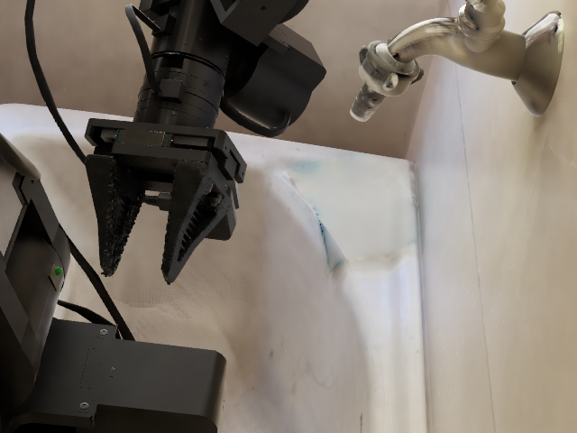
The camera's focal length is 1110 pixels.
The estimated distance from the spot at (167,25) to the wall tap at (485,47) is 11.2 inches.
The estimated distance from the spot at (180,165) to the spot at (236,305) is 11.9 inches.
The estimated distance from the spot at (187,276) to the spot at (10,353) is 23.5 inches.
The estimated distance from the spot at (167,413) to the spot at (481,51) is 10.0 inches.
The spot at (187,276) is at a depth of 39.4 inches.
